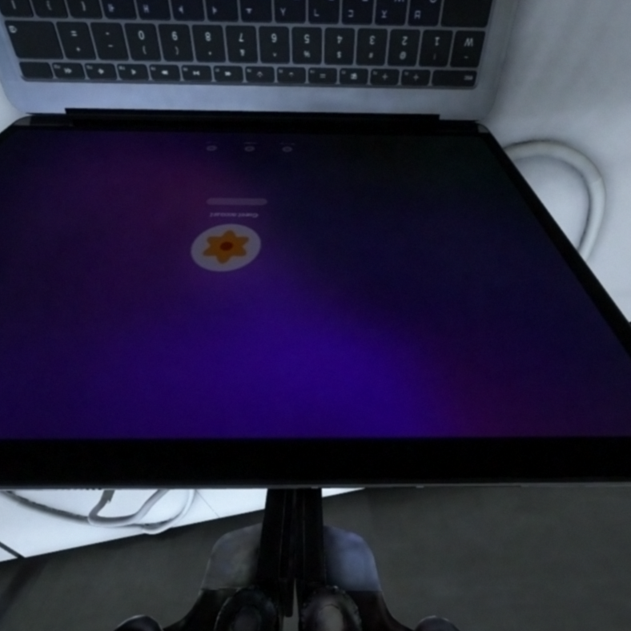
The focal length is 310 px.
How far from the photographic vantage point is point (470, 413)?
91 millimetres

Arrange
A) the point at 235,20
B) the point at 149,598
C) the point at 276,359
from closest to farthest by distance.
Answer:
the point at 276,359 → the point at 235,20 → the point at 149,598

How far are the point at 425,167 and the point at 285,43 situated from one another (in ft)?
0.36

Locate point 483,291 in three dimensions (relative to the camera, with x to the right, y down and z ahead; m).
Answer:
(0.065, -0.010, 0.118)

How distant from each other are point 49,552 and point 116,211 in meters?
0.62

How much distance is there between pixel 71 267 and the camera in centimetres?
12.2

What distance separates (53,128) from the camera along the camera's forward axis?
187 millimetres

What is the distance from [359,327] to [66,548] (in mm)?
645

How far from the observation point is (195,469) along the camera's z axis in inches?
3.22

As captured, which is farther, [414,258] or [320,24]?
[320,24]

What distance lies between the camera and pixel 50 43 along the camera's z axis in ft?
0.57

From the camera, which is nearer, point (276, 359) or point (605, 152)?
point (276, 359)

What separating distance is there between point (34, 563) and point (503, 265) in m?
0.73

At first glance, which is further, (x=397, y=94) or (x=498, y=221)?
(x=397, y=94)

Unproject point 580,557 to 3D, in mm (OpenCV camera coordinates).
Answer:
(252, 228, 294)

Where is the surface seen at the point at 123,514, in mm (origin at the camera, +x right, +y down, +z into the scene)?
(-266, 275, 435)

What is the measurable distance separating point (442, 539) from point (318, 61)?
0.45 m

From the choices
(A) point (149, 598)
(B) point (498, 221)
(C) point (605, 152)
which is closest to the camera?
(B) point (498, 221)

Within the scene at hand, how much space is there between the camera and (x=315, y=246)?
13.1 centimetres

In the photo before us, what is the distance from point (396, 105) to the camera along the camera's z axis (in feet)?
0.62

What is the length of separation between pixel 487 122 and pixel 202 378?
0.24m

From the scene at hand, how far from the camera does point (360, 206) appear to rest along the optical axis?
14.7cm

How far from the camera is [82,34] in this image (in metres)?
0.17
